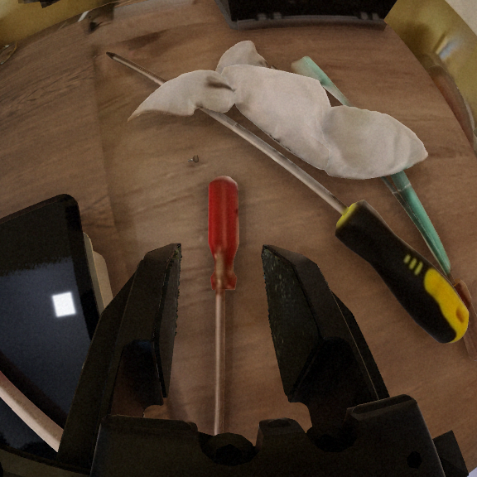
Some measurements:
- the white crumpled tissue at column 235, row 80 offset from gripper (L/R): right by 1cm
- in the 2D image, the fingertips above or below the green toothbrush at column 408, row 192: below
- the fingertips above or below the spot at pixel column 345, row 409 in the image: above
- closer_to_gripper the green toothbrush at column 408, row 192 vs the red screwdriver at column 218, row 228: the red screwdriver
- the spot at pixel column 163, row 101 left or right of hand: left
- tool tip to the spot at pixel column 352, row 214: 7cm
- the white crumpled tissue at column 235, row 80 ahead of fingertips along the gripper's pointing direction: 8cm
